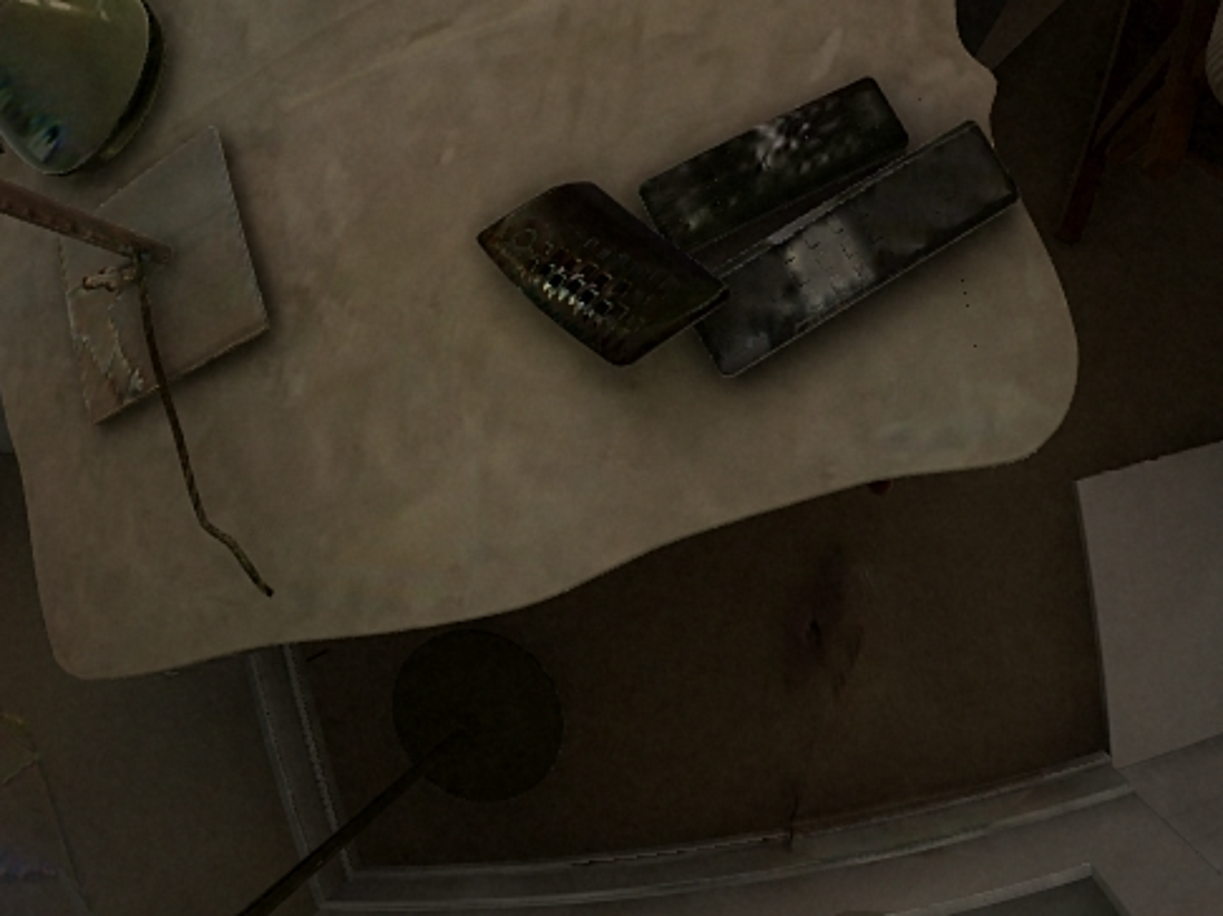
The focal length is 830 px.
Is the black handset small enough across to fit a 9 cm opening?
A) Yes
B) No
A
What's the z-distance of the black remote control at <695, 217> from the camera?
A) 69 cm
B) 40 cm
B
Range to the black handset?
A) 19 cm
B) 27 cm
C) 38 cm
C
